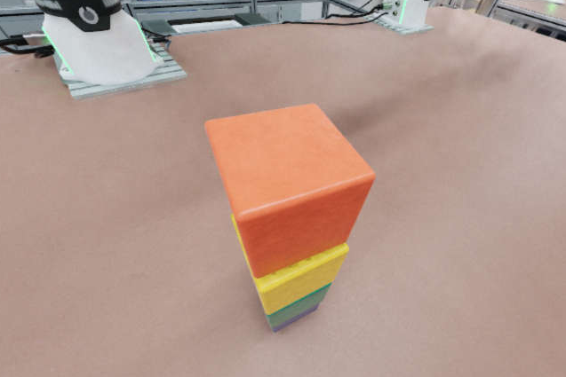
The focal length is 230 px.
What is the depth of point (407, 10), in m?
0.87
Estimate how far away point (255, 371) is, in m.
0.20
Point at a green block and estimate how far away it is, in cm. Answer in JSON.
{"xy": [309, 300], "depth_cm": 16.7}
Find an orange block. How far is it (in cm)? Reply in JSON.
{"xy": [272, 196], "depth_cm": 6.8}
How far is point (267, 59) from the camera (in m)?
0.62
